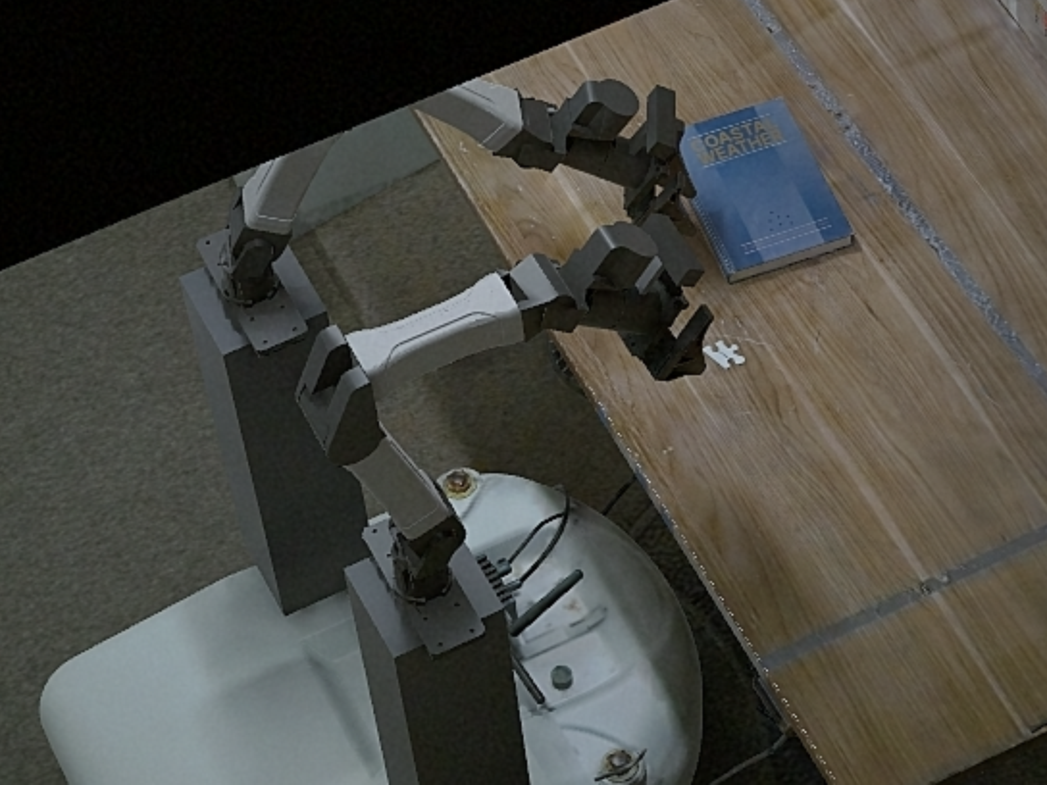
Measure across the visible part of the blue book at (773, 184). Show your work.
Actual span ≈ 17.1 cm
Edges: (696, 222), (816, 163)
Span in the image = √((816 - 696)² + (222 - 163)²) = 134 px
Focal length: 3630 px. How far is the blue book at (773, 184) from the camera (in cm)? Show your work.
Distance = focal length · actual span / span in the image = 3630 · 17.1 / 134 = 463.2 cm
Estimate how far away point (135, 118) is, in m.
2.511
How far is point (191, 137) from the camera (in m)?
2.502
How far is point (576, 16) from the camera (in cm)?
257.6
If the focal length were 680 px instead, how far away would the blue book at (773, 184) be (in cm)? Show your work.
Distance = focal length · actual span / span in the image = 680 · 17.1 / 134 = 86.8 cm
